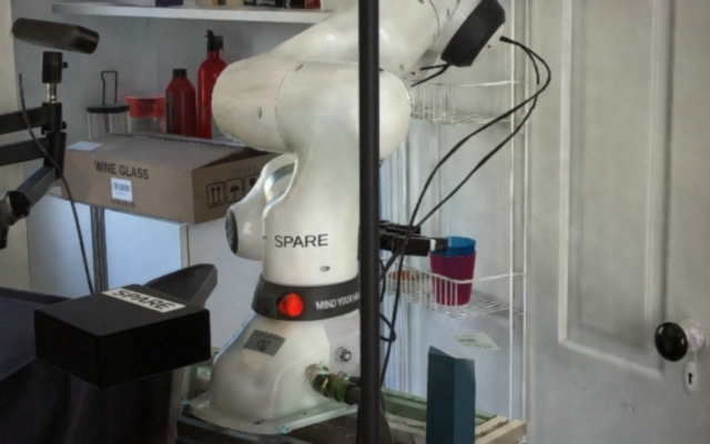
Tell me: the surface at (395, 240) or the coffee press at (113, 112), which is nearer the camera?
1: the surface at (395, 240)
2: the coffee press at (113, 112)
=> 1
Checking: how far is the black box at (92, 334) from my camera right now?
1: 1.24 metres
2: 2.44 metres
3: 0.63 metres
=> 1
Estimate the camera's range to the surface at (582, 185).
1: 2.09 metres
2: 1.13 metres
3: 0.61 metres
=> 1
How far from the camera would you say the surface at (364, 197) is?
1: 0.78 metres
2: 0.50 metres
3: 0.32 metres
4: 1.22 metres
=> 4
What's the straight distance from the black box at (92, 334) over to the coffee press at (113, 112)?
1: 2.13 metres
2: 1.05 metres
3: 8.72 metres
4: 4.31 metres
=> 1
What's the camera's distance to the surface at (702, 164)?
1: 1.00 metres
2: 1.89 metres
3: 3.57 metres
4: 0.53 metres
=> 2
